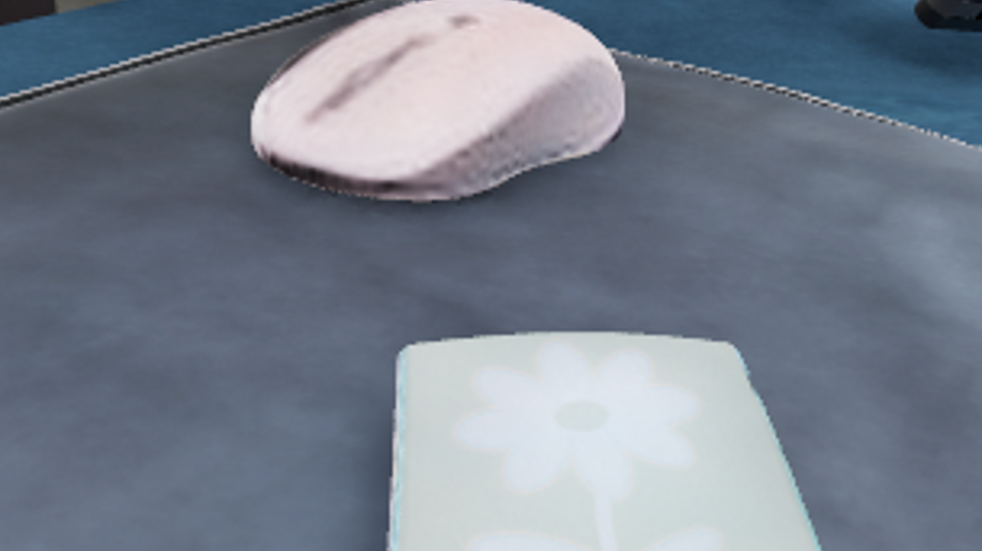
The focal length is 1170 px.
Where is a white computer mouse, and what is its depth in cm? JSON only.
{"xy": [362, 101], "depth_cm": 25.7}
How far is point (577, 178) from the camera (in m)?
0.277
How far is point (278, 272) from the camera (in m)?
0.224
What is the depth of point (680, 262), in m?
0.246
